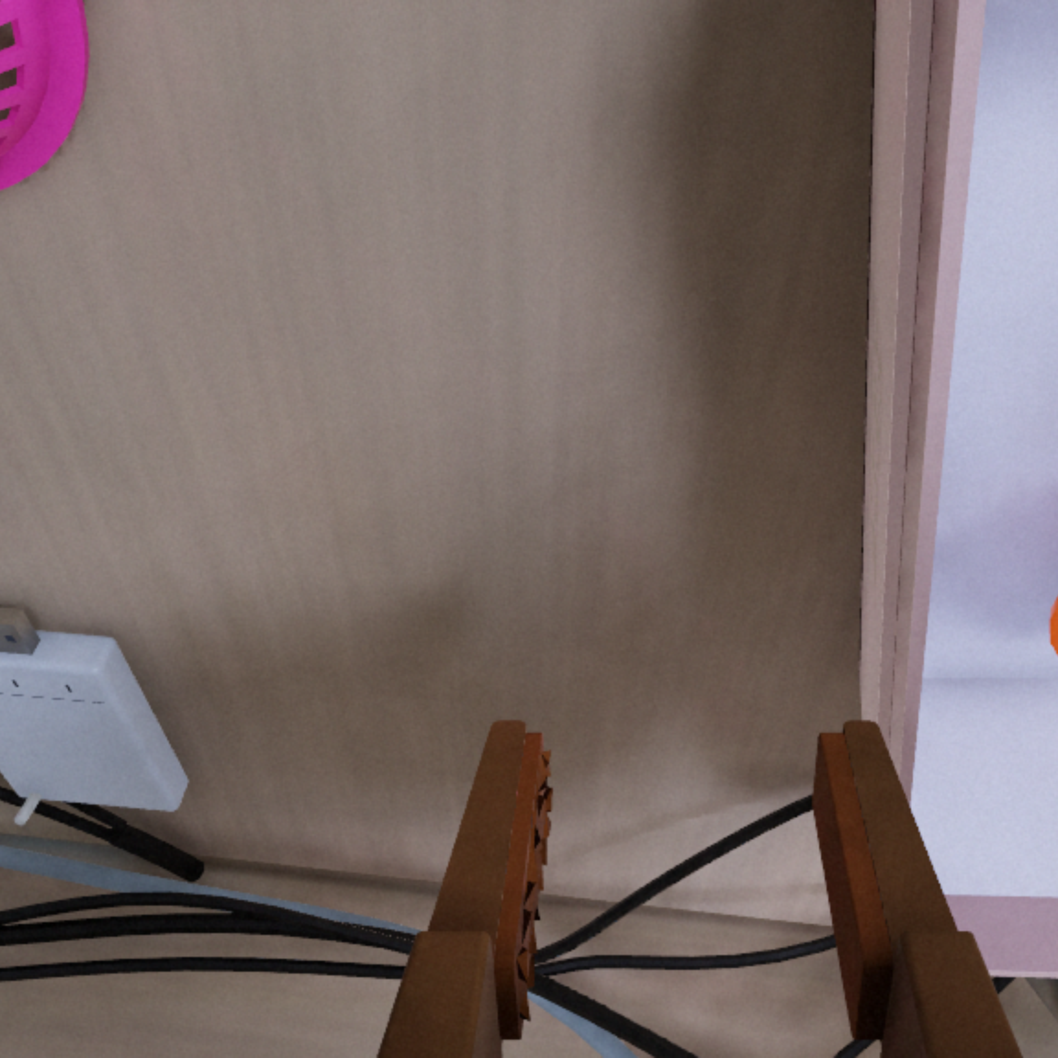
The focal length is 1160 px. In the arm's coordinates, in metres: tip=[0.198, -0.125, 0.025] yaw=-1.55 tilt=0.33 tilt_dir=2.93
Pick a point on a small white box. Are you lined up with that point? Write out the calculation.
Small white box: pixel (21, 708)
Where the gripper would land: (712, 344)
Error right in the picture ≈ -0.167 m
Error up in the picture ≈ -0.117 m
Picture right, in the arm's axes = (cos(yaw), sin(yaw)) = (cos(-1.55), sin(-1.55)) = (0.021, -1.000)
Picture up, in the arm's axes = (-sin(yaw), cos(yaw)) = (1.000, 0.021)
Move = error right * picture right + error up * picture up = -0.167 * (0.021, -1.000) + (-0.117) * (1.000, 0.021) = (-0.121, 0.165) m
New position = tip + move = (0.198, -0.125) + (-0.121, 0.165) = (0.077, 0.040) m
Length of the move = sqrt((-0.121)^2 + 0.165^2) = 0.205 m
Lined up (within 0.02 m)? 0.205 >= 0.02, so no
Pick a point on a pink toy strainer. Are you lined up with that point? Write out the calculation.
Pink toy strainer: pixel (41, 37)
Where the gripper would land: (712, 344)
Error right in the picture ≈ -0.096 m
Error up in the picture ≈ 0.052 m
Picture right, in the arm's axes = (cos(yaw), sin(yaw)) = (cos(-1.55), sin(-1.55)) = (0.021, -1.000)
Picture up, in the arm's axes = (-sin(yaw), cos(yaw)) = (1.000, 0.021)
Move = error right * picture right + error up * picture up = -0.096 * (0.021, -1.000) + 0.052 * (1.000, 0.021) = (0.050, 0.097) m
New position = tip + move = (0.198, -0.125) + (0.050, 0.097) = (0.248, -0.028) m
Length of the move = sqrt(0.050^2 + 0.097^2) = 0.109 m
Lined up (within 0.02 m)? 0.109 >= 0.02, so no
